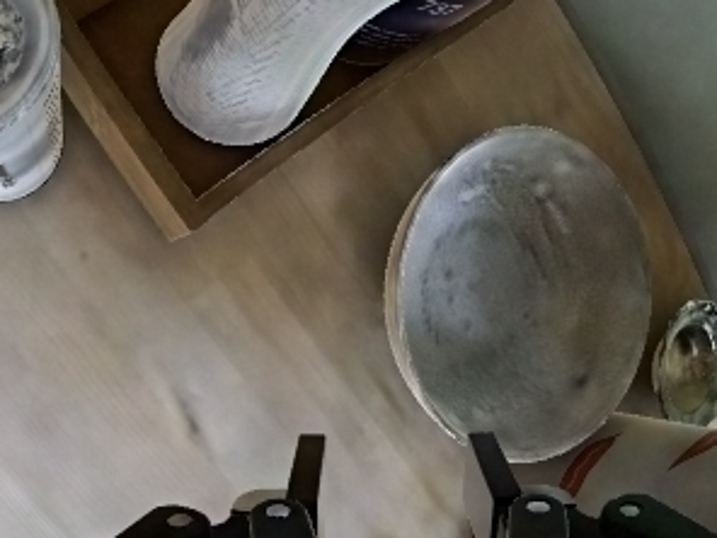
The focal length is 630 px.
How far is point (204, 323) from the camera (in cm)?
24.5
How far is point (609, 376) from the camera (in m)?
0.281
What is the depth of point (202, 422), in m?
0.240
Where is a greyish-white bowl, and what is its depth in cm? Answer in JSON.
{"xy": [468, 262], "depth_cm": 29.5}
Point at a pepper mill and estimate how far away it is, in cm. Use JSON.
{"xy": [282, 27], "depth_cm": 16.4}
